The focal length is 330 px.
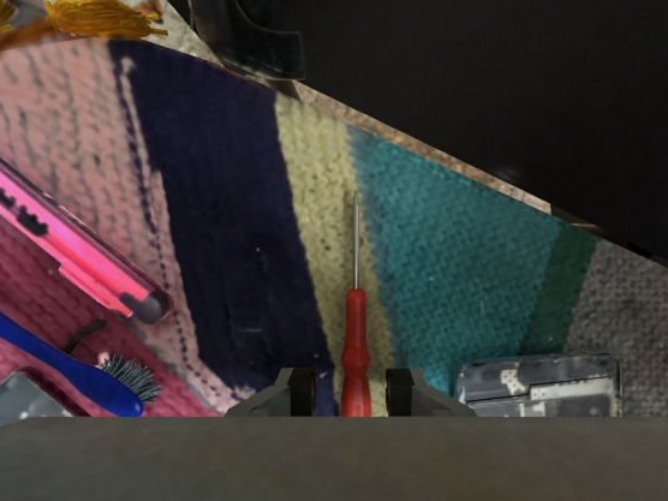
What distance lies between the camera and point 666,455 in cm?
7.3

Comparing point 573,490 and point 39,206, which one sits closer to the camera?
point 573,490

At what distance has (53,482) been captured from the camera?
74 mm

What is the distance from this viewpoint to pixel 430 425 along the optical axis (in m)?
0.086

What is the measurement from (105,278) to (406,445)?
0.134 metres

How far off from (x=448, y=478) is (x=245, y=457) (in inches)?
1.81

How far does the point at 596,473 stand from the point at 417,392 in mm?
58

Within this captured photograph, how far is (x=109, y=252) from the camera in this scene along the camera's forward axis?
0.143 meters

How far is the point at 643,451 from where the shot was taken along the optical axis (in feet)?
0.244

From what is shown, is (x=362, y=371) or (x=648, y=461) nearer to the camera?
(x=648, y=461)

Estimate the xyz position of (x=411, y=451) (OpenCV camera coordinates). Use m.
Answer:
(0.019, 0.048, 0.078)

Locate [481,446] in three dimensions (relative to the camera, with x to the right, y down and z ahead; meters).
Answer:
(0.036, 0.048, 0.078)

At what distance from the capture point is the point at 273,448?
80mm

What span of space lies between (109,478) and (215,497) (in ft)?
0.082

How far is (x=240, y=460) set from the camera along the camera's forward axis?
0.077m

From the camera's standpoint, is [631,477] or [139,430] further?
[139,430]

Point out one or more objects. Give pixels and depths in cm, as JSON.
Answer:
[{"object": "pink utility knife", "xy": [90, 276], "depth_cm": 14.2}, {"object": "red screwdriver", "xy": [359, 381], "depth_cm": 13.9}]

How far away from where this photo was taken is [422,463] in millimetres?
74
